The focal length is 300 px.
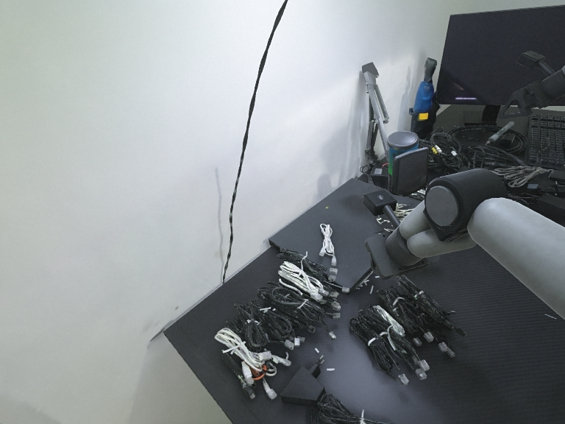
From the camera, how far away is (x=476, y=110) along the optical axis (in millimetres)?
1269

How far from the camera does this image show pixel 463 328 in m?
0.53

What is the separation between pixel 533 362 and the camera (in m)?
0.47

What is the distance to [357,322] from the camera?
53.0 centimetres

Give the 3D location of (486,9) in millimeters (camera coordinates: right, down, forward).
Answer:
(948, -941, 1370)

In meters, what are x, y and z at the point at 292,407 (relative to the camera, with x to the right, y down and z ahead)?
(0.015, 0.302, 0.457)

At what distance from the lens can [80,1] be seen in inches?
14.09

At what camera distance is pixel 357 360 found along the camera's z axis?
1.648 feet

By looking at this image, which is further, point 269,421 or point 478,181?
point 269,421

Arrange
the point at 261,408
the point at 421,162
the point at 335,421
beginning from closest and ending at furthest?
the point at 335,421 → the point at 261,408 → the point at 421,162

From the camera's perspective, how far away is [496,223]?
27.6 centimetres

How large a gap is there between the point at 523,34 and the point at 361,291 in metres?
0.91

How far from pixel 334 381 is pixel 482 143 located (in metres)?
1.00

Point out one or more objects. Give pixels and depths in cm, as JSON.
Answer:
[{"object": "white tied cable", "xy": [329, 246], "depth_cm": 67.5}]

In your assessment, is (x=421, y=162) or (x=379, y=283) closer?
(x=421, y=162)

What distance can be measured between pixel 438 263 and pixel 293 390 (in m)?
0.41

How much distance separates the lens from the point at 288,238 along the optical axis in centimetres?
73.9

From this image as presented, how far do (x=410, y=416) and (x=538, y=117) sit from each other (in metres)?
1.25
